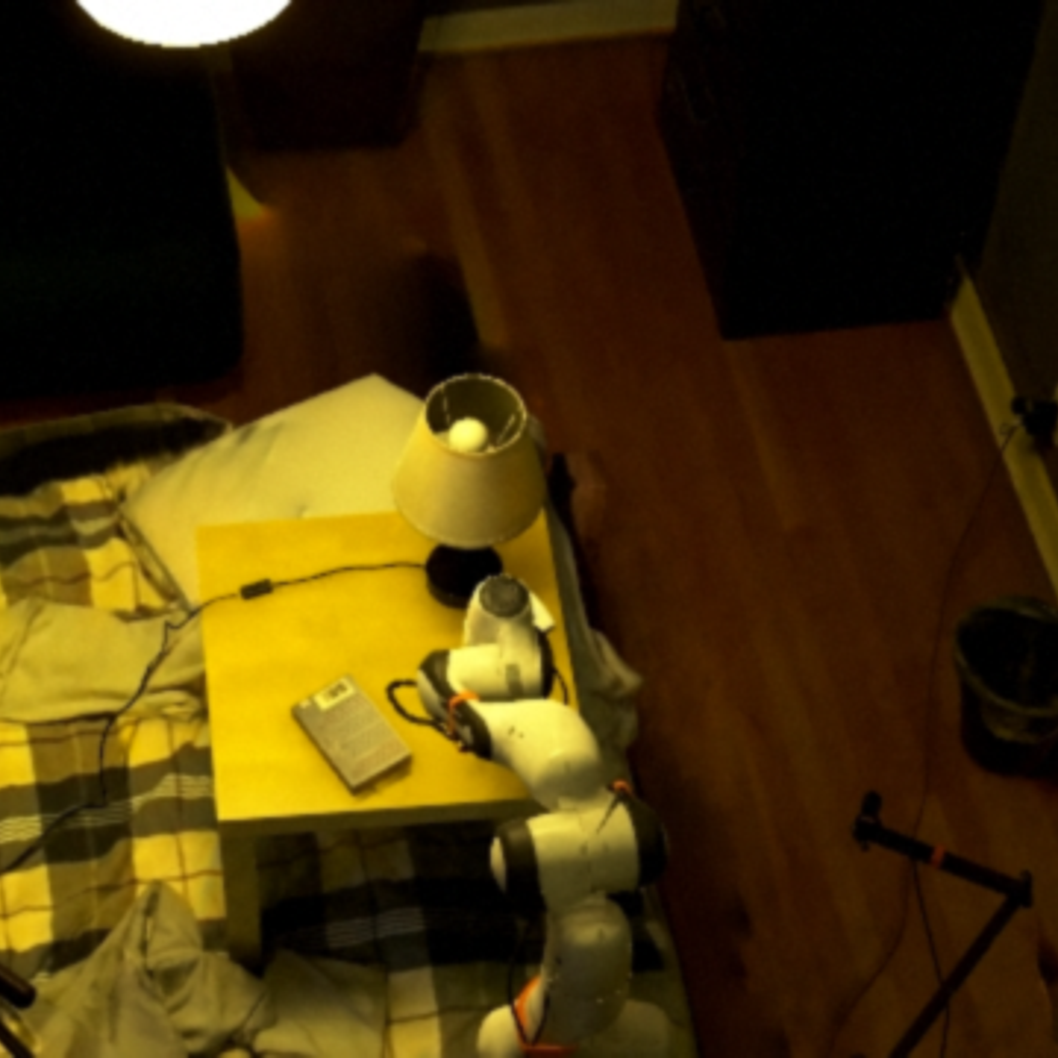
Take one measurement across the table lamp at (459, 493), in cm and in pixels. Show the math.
Actual size ≈ 21.5 cm
Edge pixels: (399, 511), (541, 470)
Apparent size = sqrt((541 - 399)^2 + (511 - 470)^2) = 148 px
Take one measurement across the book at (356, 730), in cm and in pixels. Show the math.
Actual size ≈ 11.2 cm
Edge pixels: (323, 755), (381, 712)
Apparent size = sqrt((381 - 323)^2 + (755 - 712)^2) = 72 px
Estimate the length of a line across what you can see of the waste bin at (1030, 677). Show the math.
Actual size ≈ 34.4 cm
Edge pixels: (1012, 593), (1012, 775)
Apparent size = 775 - 593 = 182 px
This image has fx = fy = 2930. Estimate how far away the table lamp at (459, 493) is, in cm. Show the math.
Distance = focal length * actual size / apparent size = 2930 * 21.5 / 148 = 425.6 cm
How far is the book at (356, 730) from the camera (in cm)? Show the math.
Distance = focal length * actual size / apparent size = 2930 * 11.2 / 72 = 455.8 cm
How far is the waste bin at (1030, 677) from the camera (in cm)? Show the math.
Distance = focal length * actual size / apparent size = 2930 * 34.4 / 182 = 553.8 cm
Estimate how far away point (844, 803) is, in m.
5.48
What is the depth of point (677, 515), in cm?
592.2
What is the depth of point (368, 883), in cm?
461.2
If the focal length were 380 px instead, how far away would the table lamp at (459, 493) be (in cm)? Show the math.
Distance = focal length * actual size / apparent size = 380 * 21.5 / 148 = 55.2 cm
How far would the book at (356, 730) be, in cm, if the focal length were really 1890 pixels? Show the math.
Distance = focal length * actual size / apparent size = 1890 * 11.2 / 72 = 294.0 cm
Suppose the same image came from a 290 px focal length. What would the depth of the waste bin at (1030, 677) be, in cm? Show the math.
Distance = focal length * actual size / apparent size = 290 * 34.4 / 182 = 54.8 cm
